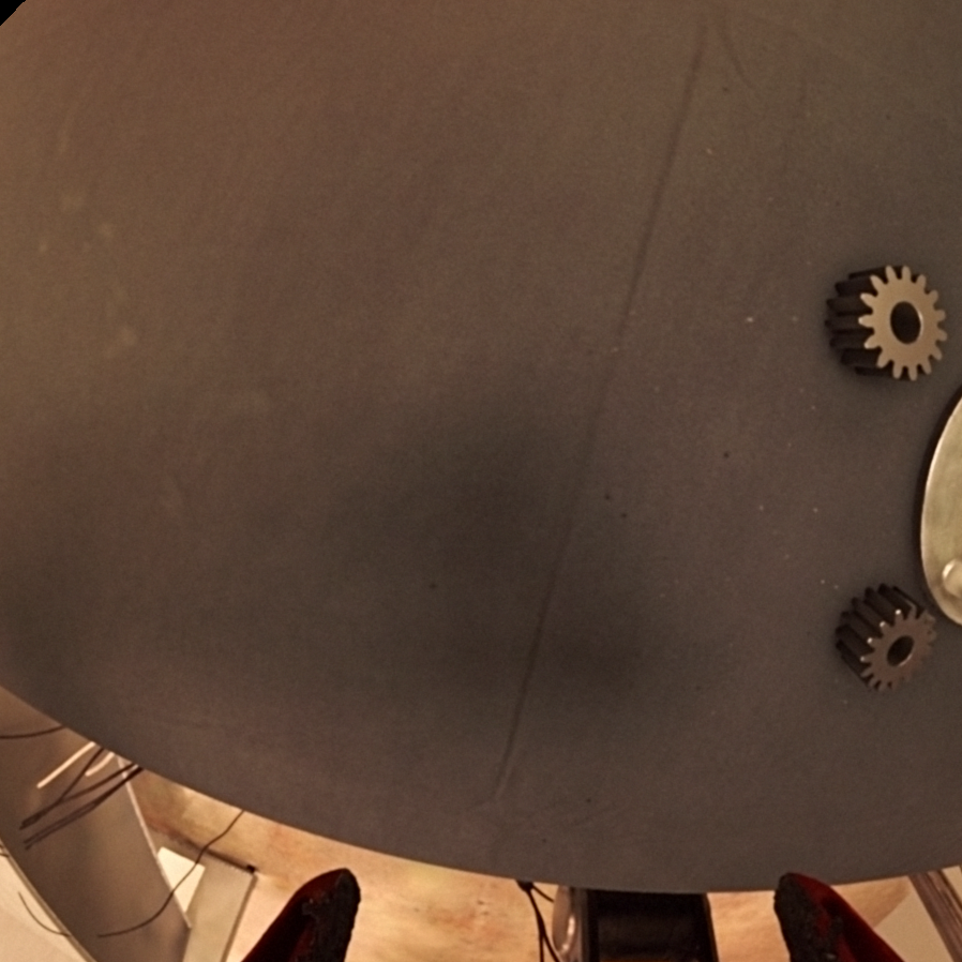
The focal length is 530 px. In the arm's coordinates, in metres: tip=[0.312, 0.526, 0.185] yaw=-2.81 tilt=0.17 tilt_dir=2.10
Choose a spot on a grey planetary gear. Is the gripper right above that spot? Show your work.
Grey planetary gear: at (883, 344)
Spot straight below the gripper: (555, 618)
Offset right in the image ≈ 0.111 m
Offset up in the image ≈ 0.112 m
Image right, in the arm's axes = (cos(yaw), sin(yaw)) = (cos(-2.81), sin(-2.81)) = (-0.946, -0.326)
Image up, in the arm's axes = (-sin(yaw), cos(yaw)) = (0.326, -0.946)
Move = offset right * image right + offset up * image up = 0.111 * (-0.946, -0.326) + 0.112 * (0.326, -0.946) = (-0.068, -0.142) m
New position = tip + move = (0.312, 0.526) + (-0.068, -0.142) = (0.244, 0.384) m
Distance to move = sqrt((-0.068)^2 + (-0.142)^2) = 0.157 m
Lined up (within 0.02 m)? 0.157 >= 0.02, so no
